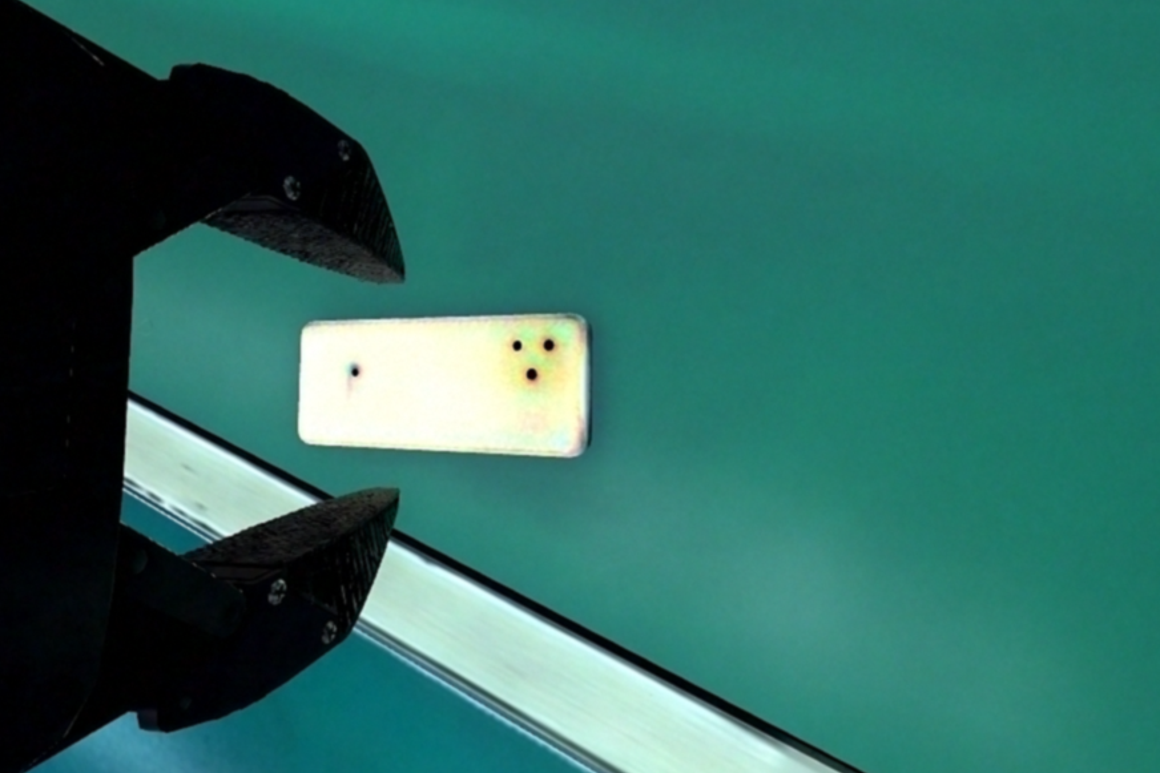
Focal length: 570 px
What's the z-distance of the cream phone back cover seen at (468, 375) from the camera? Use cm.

21

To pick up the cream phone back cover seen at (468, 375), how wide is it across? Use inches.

2

